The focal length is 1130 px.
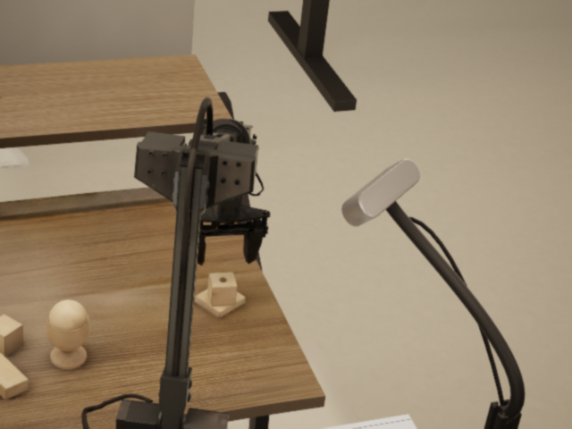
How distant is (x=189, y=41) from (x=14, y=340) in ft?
6.662

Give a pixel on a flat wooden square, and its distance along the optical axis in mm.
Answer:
(204, 303), 1376 mm

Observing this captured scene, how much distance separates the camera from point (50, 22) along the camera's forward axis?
303.8 cm

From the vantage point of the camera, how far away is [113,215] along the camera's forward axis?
152.7cm

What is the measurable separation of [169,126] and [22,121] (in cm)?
18.8

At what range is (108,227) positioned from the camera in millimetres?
1503

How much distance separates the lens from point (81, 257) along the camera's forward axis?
144.2cm

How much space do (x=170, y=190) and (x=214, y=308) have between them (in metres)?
0.402

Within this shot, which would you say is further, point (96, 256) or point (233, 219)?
point (96, 256)

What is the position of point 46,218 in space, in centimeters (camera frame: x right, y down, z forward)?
(-32.1, 0.5, 150.7)

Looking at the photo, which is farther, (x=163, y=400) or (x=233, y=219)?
(x=233, y=219)

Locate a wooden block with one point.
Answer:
(224, 287)

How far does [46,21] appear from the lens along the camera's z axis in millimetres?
3033

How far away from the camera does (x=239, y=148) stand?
1001 millimetres

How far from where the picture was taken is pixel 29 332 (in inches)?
51.69

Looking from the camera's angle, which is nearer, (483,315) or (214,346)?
(483,315)

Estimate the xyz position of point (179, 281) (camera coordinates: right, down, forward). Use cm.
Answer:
(-9.4, 5.9, 99.5)

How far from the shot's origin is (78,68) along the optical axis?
1587mm

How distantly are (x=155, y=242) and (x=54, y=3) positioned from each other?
1.700 meters

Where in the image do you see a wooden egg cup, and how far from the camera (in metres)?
(68, 348), 1.244 metres
